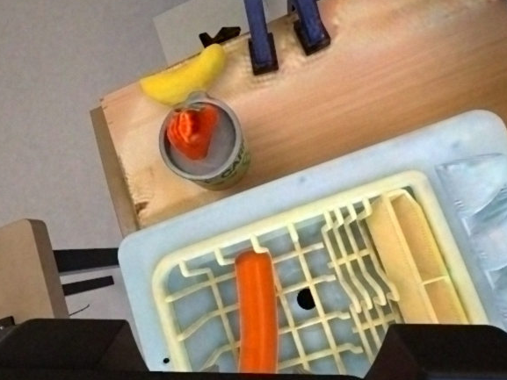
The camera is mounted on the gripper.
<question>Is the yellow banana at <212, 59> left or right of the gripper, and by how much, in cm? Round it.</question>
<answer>4 cm left.</answer>
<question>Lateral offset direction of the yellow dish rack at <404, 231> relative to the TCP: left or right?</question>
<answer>Right.</answer>
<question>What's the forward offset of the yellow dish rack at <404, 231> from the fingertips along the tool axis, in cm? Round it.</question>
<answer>7 cm.</answer>
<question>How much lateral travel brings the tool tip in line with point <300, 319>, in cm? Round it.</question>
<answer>4 cm right.</answer>
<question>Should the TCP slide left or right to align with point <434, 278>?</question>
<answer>Right.</answer>
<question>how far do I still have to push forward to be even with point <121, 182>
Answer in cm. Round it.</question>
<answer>19 cm.</answer>
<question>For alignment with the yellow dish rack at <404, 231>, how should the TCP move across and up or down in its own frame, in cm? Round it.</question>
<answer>9 cm right, 5 cm up.</answer>
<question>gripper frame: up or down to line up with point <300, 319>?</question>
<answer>Down.</answer>
